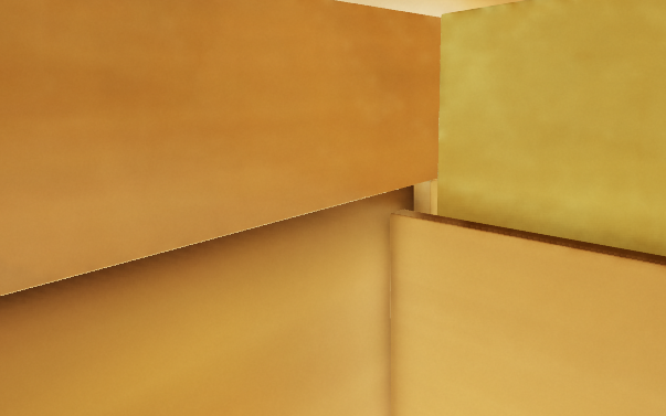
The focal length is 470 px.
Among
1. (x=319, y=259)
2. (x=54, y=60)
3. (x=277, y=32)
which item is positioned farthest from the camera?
(x=319, y=259)

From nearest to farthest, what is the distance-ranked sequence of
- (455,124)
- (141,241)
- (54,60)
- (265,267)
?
(54,60) → (141,241) → (265,267) → (455,124)

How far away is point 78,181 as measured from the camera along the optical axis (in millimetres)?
115

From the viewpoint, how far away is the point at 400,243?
22.3cm

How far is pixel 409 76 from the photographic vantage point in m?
0.206

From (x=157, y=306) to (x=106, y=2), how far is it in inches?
3.44

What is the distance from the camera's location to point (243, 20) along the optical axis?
0.466 ft

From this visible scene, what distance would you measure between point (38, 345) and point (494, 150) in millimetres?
185

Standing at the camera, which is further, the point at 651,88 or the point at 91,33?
the point at 651,88

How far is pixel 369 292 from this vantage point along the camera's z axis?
22.2cm

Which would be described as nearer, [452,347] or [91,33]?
[91,33]

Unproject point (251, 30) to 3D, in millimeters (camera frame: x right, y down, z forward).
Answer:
(-26, -56, 144)

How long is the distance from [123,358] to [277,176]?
0.075 m

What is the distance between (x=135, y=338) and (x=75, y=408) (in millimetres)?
24

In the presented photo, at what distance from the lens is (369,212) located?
214 millimetres

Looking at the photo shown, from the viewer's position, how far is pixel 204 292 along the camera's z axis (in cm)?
15.6

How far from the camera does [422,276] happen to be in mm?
218

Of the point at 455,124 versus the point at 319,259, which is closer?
the point at 319,259

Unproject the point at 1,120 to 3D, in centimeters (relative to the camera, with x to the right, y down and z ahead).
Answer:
(-7.4, -1.9, 10.2)

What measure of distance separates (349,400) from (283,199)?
114mm

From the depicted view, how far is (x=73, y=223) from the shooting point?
116 mm

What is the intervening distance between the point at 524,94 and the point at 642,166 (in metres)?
0.052

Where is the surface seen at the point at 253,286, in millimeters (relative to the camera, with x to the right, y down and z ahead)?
(-29, 29, 171)
